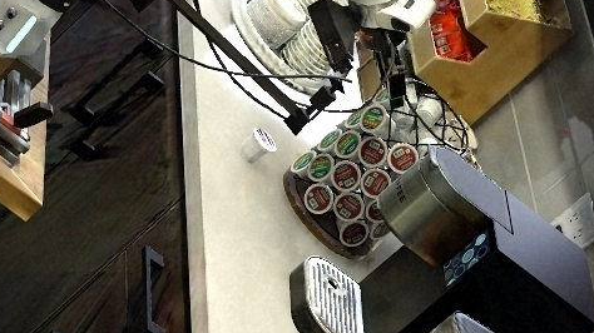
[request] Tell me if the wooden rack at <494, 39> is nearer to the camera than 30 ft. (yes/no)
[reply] Yes
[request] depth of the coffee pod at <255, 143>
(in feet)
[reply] Close to 14.1 ft.
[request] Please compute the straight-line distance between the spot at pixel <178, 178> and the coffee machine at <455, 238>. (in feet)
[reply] About 1.7 ft apart.
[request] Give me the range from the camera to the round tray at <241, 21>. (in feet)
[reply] That's 15.2 ft.
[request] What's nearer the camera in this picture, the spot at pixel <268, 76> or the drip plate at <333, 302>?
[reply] I'd say the spot at pixel <268, 76>.
